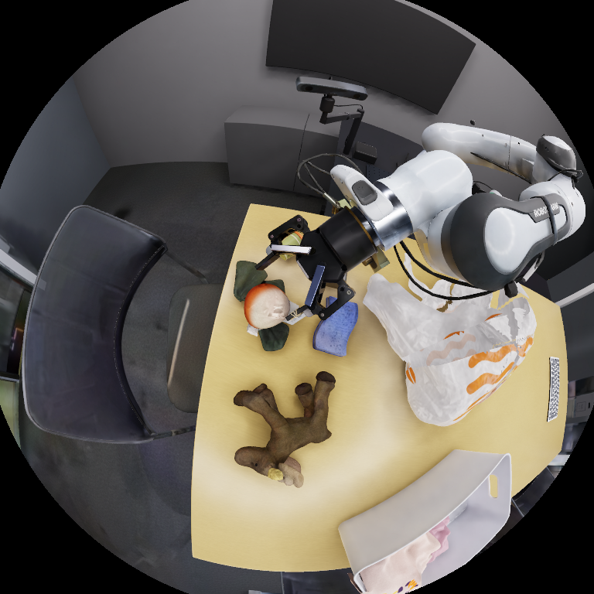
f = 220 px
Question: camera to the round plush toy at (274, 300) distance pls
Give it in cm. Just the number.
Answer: 34.0

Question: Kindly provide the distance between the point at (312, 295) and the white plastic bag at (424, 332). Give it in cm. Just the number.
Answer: 19.3

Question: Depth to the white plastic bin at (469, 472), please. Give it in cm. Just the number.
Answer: 23.8

